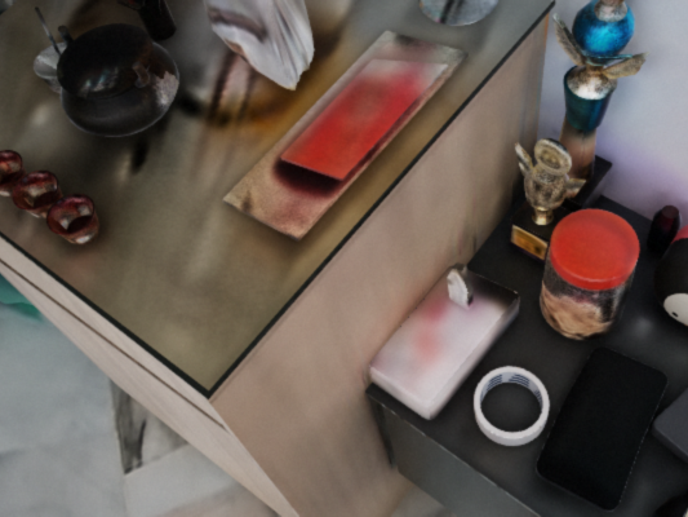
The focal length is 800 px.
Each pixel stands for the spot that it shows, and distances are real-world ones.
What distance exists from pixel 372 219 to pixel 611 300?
1.104 ft

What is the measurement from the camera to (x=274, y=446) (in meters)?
0.921

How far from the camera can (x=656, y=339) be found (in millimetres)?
1050

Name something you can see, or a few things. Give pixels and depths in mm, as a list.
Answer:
- black slab (591,459): 964 mm
- red cup (79,230): 799 mm
- clear jar (598,299): 959 mm
- dark round pot (94,98): 860 mm

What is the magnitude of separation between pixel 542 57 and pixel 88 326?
2.147 feet

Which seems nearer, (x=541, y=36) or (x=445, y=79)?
(x=445, y=79)

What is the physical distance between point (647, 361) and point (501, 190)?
0.294m

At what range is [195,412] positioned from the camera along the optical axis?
98.4cm

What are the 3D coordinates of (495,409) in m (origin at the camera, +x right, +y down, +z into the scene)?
(0.194, 0.193, 1.032)

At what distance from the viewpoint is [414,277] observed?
3.303 ft

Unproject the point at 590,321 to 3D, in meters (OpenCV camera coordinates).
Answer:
(0.309, 0.078, 1.006)

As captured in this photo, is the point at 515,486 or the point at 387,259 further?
the point at 515,486

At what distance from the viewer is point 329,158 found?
2.724 ft

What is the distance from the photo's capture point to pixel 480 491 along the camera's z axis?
42.38 inches

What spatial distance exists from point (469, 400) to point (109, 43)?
615 mm

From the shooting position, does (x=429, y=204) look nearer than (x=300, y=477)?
Yes

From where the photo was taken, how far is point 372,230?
842 mm

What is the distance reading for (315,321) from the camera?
84.3cm
